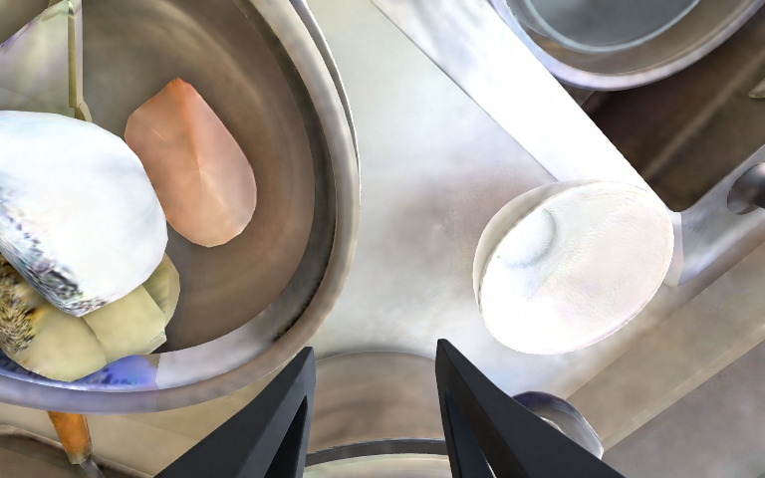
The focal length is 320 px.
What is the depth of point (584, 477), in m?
0.049
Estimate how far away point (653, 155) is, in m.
0.335
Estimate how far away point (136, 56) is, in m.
0.191
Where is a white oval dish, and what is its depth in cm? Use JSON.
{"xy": [584, 245], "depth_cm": 26.5}
